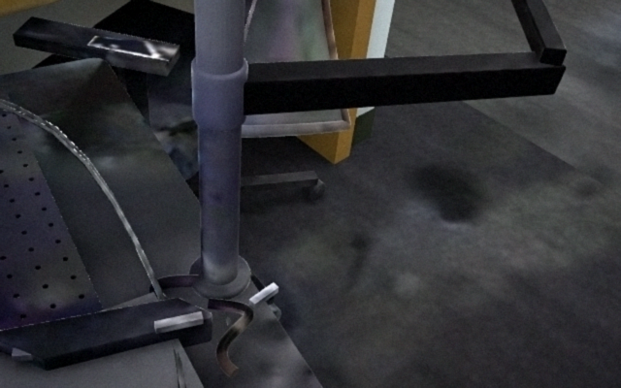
distance camera point x=585, y=272
Use metres. Just the number. 1.75
Compare point x=484, y=73 with point x=461, y=320: which one is closer to the camera? point x=484, y=73
Let me know whether point x=361, y=373 is farther from the camera than 3.1 m. Return a boolean. False
What's the depth of point x=211, y=329 in this frame? Use metres. Just the number. 0.60
Out of point x=103, y=170 and point x=340, y=242, which one is the farther away? point x=340, y=242
